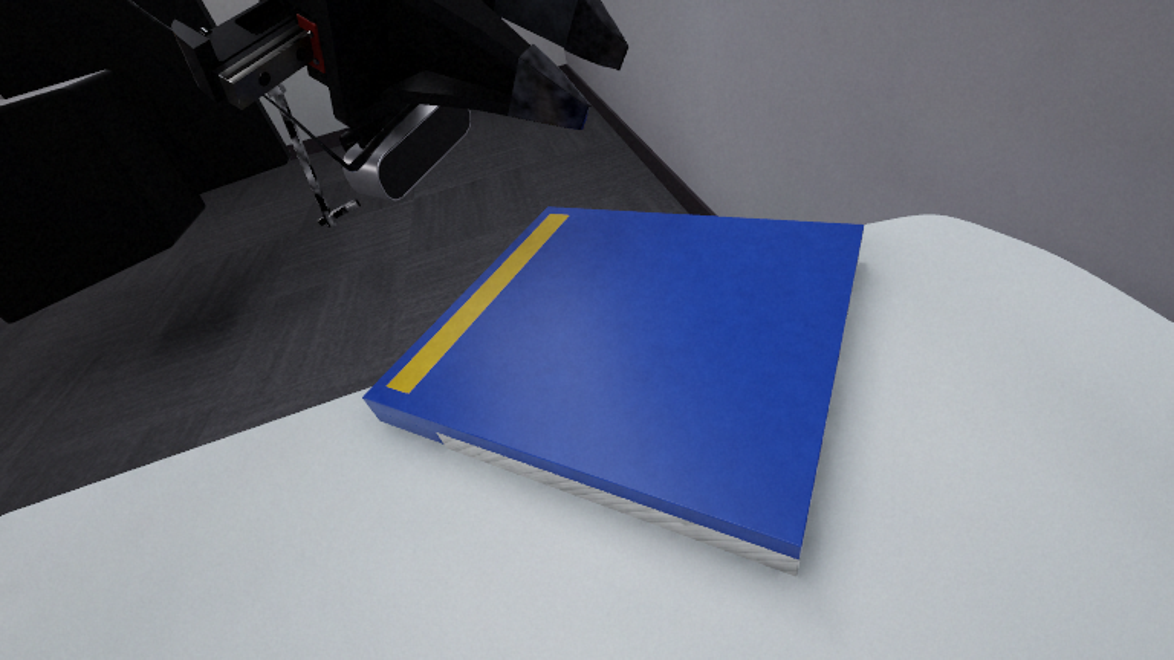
I'm wondering whether the blue rectangular panel at (x=629, y=332) is less wide than 8cm. Return a boolean.
false
Looking at this photo, what's the depth of the blue rectangular panel at (x=629, y=332)?
14.8cm
